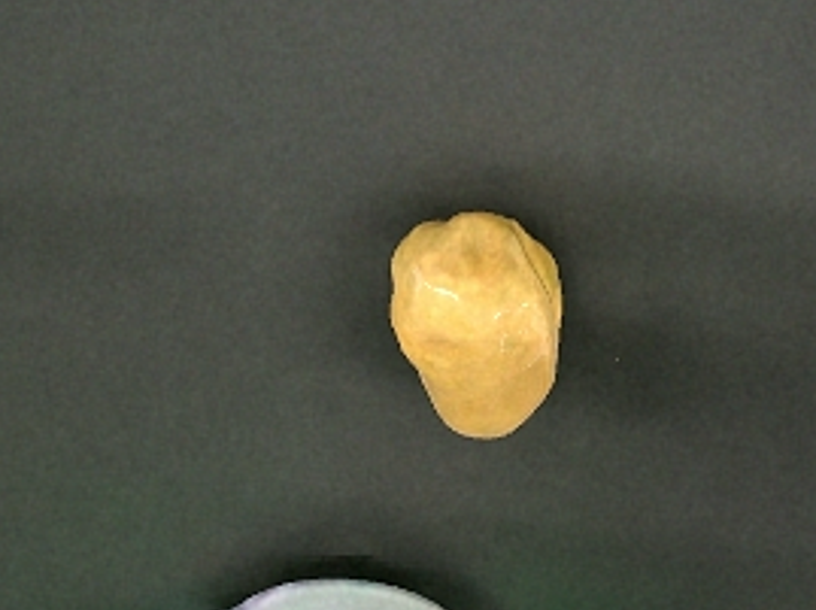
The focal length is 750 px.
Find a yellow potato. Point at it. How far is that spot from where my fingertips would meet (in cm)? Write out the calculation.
Where the fingertips would meet: at (510, 601), depth ≈ 12.0 cm
Yellow potato: at (471, 344), depth ≈ 26.3 cm
Ahead = object depth - fingertip depth = 26.3 - 12.0 = 14.3 cm
Right of the fingertips ≈ -1.2 cm
Down from the fingertips ≈ -3.6 cm
Total distance = sqrt(ahead^2 + right^2 + down^2) = sqrt(14.3^2 + (-1.2)^2 + (-3.6)^2) = 14.8 cm
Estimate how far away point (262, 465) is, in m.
0.389
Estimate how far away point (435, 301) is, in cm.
25.8
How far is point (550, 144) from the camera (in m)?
0.282
